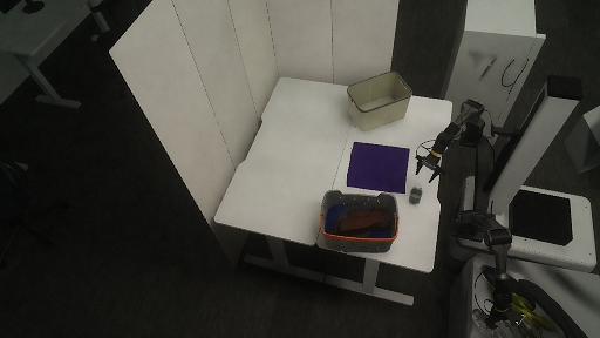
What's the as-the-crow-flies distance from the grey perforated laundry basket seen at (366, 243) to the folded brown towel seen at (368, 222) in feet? Approx. 0.4 feet
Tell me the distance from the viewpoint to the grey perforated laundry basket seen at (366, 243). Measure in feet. Approx. 6.3 feet
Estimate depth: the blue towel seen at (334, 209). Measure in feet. Approx. 6.9 feet
